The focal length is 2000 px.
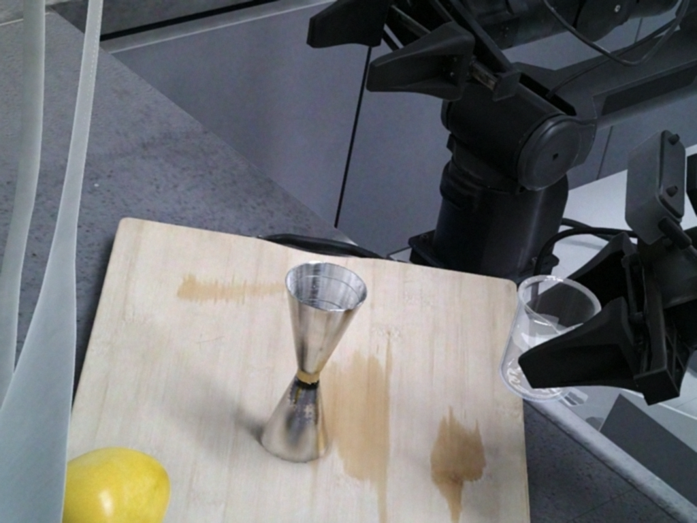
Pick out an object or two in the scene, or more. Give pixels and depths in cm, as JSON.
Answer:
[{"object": "silver metal jigger", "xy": [320, 317], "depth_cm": 111.6}]

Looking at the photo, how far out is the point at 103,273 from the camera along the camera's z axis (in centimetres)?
133.5

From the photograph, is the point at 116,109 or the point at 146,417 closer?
the point at 146,417

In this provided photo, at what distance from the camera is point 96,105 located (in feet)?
4.97

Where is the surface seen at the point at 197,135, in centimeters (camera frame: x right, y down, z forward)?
(-11.3, -9.4, 150.1)

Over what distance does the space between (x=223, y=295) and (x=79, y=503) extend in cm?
29.6

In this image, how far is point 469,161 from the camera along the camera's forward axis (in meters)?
1.51

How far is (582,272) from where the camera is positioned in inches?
45.64

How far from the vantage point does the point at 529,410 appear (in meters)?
1.29

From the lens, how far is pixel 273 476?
1.16 m

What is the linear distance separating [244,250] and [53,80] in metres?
0.27

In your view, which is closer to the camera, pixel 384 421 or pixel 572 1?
pixel 384 421

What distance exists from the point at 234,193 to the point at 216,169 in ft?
0.11

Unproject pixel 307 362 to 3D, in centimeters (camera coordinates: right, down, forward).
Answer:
(-2.4, 5.8, 114.8)

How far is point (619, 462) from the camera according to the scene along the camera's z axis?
4.129ft

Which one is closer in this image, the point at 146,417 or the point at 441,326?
the point at 146,417

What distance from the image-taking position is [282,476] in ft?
3.82

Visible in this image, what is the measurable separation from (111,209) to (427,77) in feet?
0.79
